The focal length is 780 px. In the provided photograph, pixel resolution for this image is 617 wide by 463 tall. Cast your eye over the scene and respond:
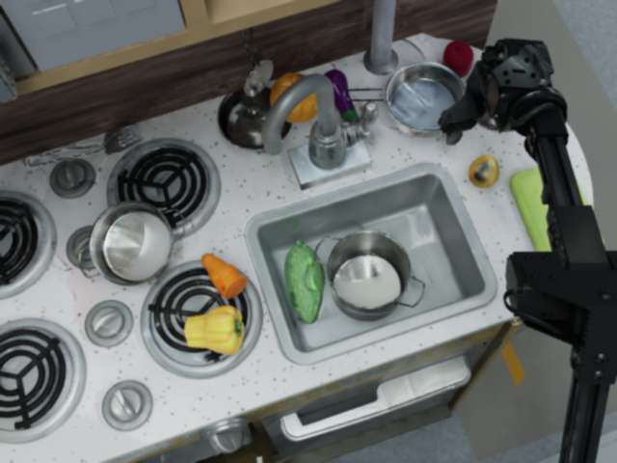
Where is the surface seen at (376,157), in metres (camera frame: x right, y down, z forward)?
(0.084, -0.091, 0.956)

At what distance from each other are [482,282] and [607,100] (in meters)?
0.90

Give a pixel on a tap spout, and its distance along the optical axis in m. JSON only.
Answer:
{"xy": [278, 115], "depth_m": 0.758}

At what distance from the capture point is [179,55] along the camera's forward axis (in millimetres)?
898

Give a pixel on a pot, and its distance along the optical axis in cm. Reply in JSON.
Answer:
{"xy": [362, 275], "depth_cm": 96.3}

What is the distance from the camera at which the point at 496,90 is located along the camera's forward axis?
660 mm

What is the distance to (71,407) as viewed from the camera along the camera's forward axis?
839mm

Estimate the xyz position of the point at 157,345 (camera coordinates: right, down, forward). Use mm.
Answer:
(-167, 127, 861)

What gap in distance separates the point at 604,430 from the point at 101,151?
3.195 ft

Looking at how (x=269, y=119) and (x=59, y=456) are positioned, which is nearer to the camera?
(x=269, y=119)

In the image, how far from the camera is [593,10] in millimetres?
1706

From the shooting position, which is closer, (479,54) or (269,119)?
(269,119)

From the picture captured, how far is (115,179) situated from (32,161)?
0.12m

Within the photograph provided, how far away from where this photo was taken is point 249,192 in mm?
943

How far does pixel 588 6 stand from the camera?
1710 mm

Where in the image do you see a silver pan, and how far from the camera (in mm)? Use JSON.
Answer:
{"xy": [416, 104], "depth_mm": 981}

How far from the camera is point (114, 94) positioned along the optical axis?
920mm

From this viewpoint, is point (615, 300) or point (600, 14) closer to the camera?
point (615, 300)

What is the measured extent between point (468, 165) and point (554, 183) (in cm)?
35.7

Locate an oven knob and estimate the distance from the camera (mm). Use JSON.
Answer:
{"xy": [226, 438], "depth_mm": 883}

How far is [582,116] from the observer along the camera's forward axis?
160.2cm
